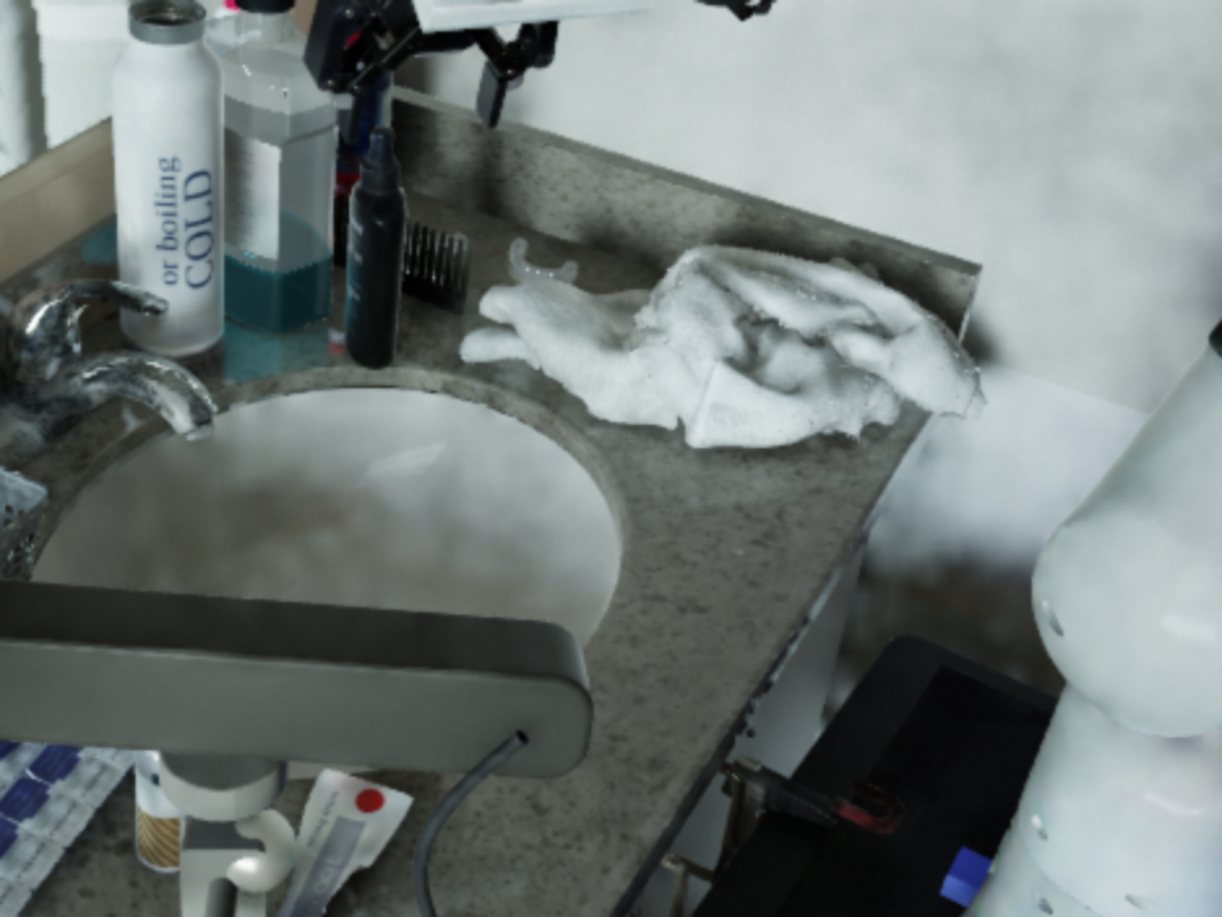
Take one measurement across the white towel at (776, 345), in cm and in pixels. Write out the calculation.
True size ≈ 34.9 cm
Edges: (458, 345), (961, 345)
Apparent size = 961 - 458 = 503 px
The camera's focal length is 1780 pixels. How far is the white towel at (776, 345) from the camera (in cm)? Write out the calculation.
Distance from the camera = focal length × true size / apparent size = 1780 × 34.9 / 503 = 123.5 cm
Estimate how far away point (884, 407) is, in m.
1.242
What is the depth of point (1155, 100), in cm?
116.9
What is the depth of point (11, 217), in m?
1.167
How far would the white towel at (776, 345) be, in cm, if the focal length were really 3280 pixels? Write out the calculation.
Distance from the camera = focal length × true size / apparent size = 3280 × 34.9 / 503 = 227.6 cm
